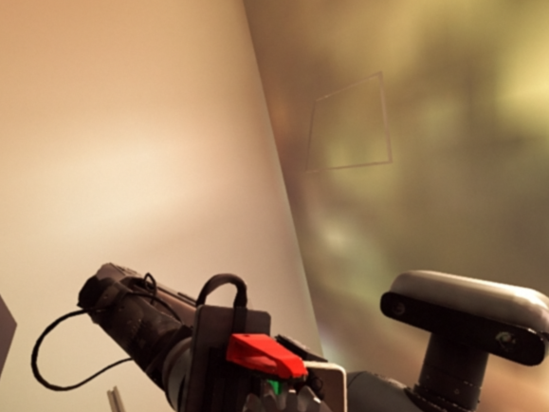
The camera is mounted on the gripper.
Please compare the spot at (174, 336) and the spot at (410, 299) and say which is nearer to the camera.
The spot at (174, 336)
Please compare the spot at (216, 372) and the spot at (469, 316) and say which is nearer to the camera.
The spot at (216, 372)
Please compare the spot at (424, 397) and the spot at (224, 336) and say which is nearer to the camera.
The spot at (224, 336)
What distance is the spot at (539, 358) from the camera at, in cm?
26.5 centimeters
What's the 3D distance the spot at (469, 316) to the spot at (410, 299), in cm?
6.9 centimeters
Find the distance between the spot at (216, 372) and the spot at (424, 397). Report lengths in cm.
31.6 centimeters
